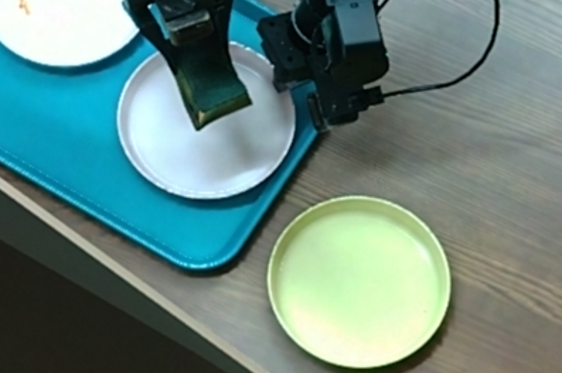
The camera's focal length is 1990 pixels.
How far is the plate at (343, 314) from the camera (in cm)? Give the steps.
Physical span ≈ 18.1 cm
Edges: (295, 218), (421, 344)
Apparent span = √((421 - 295)² + (344 - 218)²) = 178 px
Distance from the camera = focal length · physical span / apparent span = 1990 · 18.1 / 178 = 202.4 cm
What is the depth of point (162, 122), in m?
2.081
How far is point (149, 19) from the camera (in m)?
1.928
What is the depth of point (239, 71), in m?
2.110
